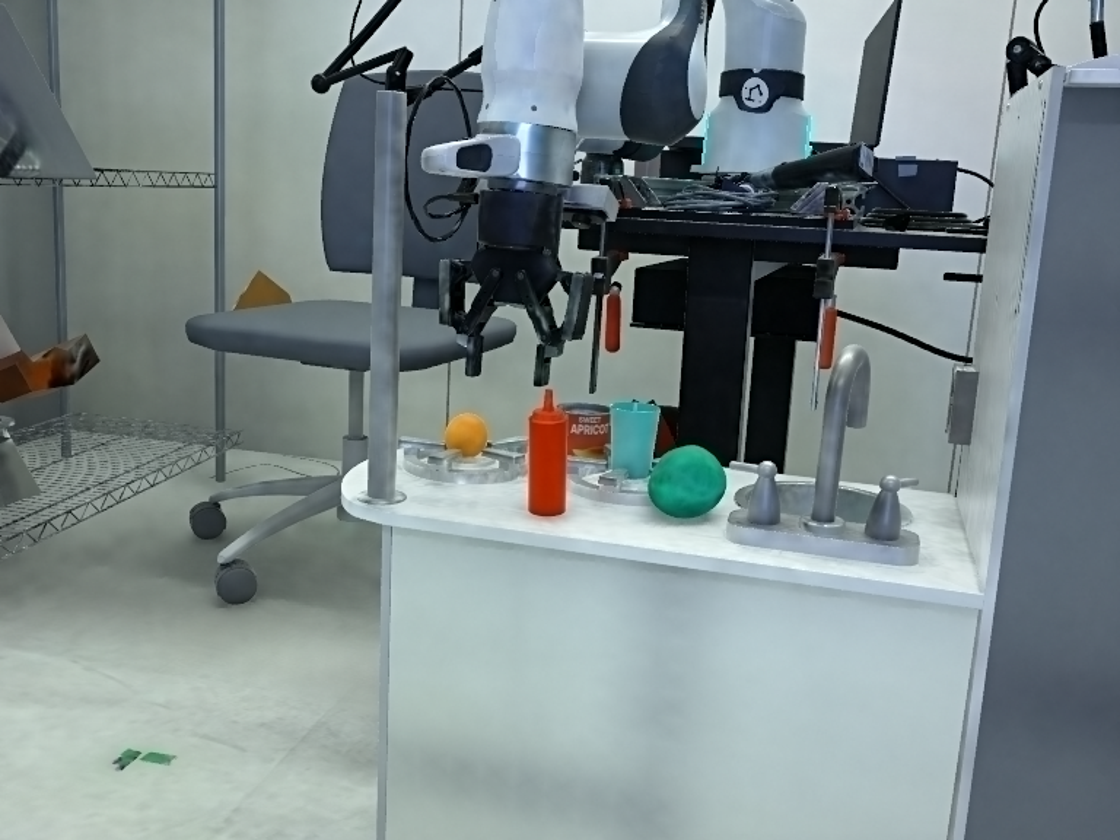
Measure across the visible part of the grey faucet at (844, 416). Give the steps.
Actual size ~ 14.9 cm
Endpoints: (832, 521), (853, 344)
Size in the image = sqrt((853 - 832)**2 + (521 - 344)**2) = 178 px
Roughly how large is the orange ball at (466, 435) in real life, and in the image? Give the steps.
Actual size ~ 4.4 cm
Endpoints: (466, 414), (466, 457)
Size in the image = 457 - 414 = 43 px
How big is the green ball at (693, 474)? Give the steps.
Actual size ~ 6.8 cm
Endpoints: (665, 514), (710, 452)
Size in the image = sqrt((710 - 665)**2 + (514 - 452)**2) = 77 px
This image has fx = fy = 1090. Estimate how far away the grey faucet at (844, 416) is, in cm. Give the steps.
Distance from the camera = focal length * actual size / size in the image = 1090 * 14.9 / 178 = 91.2 cm
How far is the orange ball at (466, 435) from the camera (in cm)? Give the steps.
Distance from the camera = focal length * actual size / size in the image = 1090 * 4.4 / 43 = 111.5 cm
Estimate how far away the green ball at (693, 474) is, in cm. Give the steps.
Distance from the camera = focal length * actual size / size in the image = 1090 * 6.8 / 77 = 96.3 cm
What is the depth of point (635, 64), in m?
0.952
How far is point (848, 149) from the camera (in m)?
1.356
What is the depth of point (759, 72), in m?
1.491
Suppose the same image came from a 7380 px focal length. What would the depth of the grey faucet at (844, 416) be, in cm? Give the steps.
Distance from the camera = focal length * actual size / size in the image = 7380 * 14.9 / 178 = 617.8 cm
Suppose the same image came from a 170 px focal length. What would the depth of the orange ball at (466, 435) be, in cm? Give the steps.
Distance from the camera = focal length * actual size / size in the image = 170 * 4.4 / 43 = 17.4 cm
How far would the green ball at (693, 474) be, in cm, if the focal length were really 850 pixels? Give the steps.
Distance from the camera = focal length * actual size / size in the image = 850 * 6.8 / 77 = 75.1 cm
